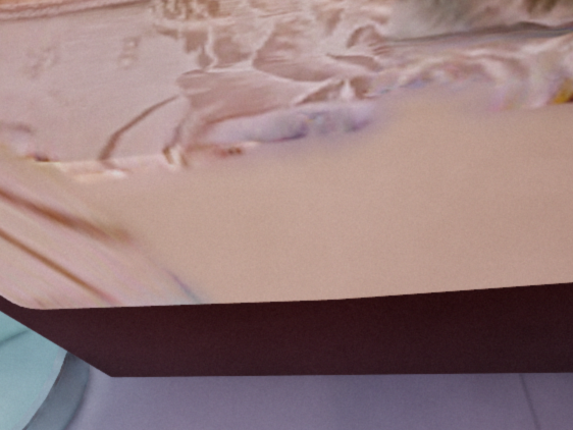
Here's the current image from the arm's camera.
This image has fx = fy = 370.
Q: Compute the depth of the surface at [187, 340] in camera coordinates. Give it in metres. No need to be exact.
A: Maybe 0.47 metres.
Q: Give the 3D distance separating the surface at [116, 310] and the surface at [8, 319]. Give it in metres. No need to be exact.
A: 0.42 metres
Q: What's the z-distance of the surface at [560, 317] from the camera (metres)? No need to be exact.
A: The camera is 0.36 metres from the surface at [560, 317].
